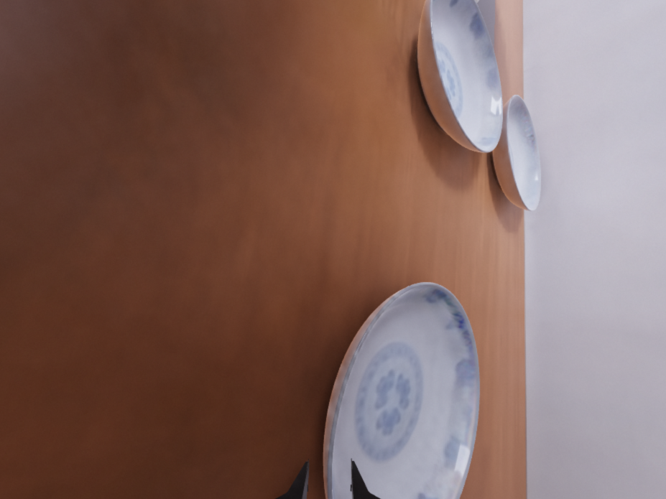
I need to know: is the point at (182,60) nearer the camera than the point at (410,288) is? yes
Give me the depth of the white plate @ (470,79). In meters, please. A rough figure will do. 0.37
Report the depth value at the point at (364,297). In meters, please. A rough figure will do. 0.22
